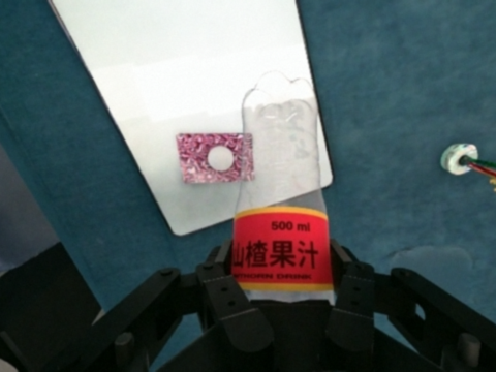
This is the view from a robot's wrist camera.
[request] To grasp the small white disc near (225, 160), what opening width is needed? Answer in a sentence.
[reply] That'd be about 2.9 cm.
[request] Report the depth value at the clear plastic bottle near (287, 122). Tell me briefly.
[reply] 15.6 cm.
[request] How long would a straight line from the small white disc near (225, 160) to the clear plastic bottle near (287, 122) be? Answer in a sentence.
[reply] They're about 13.1 cm apart.
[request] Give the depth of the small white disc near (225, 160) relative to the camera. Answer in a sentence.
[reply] The depth is 27.1 cm.
